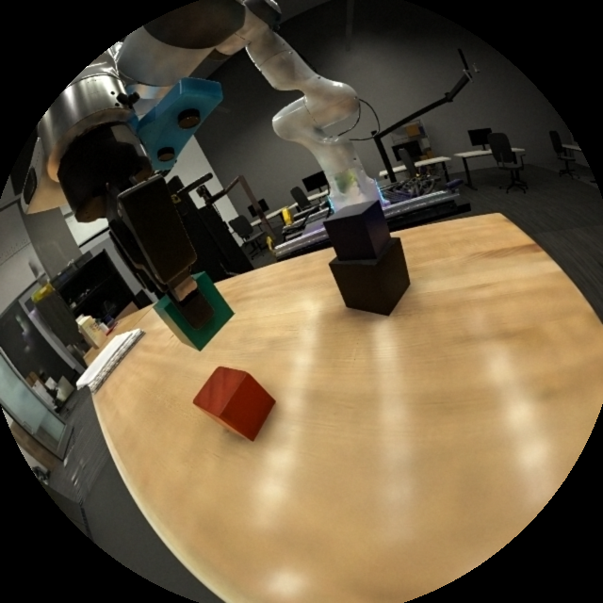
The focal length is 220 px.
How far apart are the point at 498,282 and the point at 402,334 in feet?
0.47

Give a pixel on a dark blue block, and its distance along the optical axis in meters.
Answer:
(351, 241), 0.217 meters

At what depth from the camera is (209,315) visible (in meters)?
0.16

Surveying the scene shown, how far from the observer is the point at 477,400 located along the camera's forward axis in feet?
0.38

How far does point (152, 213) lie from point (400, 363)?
0.22 m

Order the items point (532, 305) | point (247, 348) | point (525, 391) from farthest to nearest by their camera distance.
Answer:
1. point (247, 348)
2. point (532, 305)
3. point (525, 391)

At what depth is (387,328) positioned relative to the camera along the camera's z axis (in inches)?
8.81

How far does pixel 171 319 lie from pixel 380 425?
175 millimetres

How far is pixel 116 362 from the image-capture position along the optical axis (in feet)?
1.84

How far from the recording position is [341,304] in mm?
298

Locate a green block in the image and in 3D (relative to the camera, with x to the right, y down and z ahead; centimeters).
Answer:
[190,334], at (-8.3, 2.4, 14.8)

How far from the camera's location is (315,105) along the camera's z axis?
1.273ft

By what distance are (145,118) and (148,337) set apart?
717mm

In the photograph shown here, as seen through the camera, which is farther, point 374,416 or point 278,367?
point 278,367

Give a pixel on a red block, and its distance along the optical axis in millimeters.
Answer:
(250, 402), 181 millimeters

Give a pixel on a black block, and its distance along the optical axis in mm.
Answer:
(377, 297), 231 mm

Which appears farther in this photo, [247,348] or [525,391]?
[247,348]

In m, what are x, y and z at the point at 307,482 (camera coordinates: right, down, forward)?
(0.005, 0.136, 0.126)

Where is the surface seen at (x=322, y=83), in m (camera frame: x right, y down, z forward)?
(0.051, -0.529, 0.342)

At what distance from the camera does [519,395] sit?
0.09 metres

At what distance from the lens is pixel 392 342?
0.20 meters
